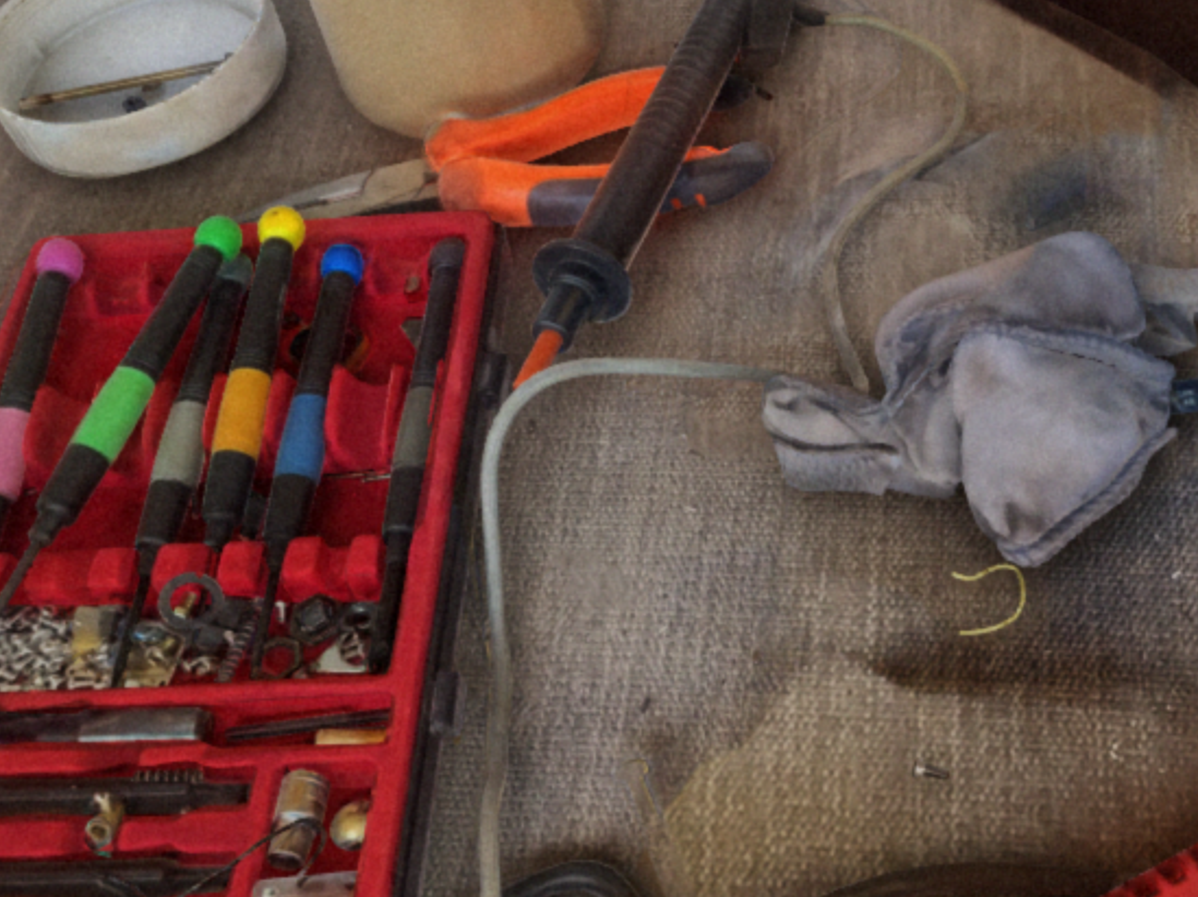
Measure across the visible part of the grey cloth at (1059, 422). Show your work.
Actual span ≈ 6.9 cm
Endpoints: (964, 270), (1112, 507)
Span in pixels = sqrt((1112 - 964)^2 + (507 - 270)^2) = 279 px
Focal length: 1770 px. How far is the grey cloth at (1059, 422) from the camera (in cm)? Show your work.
Depth = focal length * actual span / span in pixels = 1770 * 6.9 / 279 = 43.8 cm
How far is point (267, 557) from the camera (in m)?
0.437
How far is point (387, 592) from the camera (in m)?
0.427
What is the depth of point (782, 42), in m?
0.545
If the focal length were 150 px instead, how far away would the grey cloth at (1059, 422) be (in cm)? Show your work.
Depth = focal length * actual span / span in pixels = 150 * 6.9 / 279 = 3.7 cm
